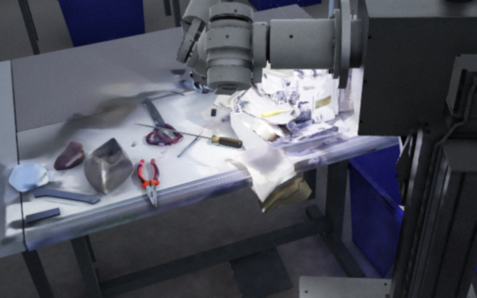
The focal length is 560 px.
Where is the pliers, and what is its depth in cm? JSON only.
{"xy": [148, 185], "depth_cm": 159.0}
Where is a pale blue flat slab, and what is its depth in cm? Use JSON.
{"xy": [29, 178], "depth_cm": 163.1}
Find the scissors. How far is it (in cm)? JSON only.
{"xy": [169, 141], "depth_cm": 174.6}
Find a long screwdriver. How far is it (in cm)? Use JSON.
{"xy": [232, 142], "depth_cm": 171.1}
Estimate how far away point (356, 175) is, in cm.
207.7
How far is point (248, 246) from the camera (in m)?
2.214
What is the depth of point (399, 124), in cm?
104.9
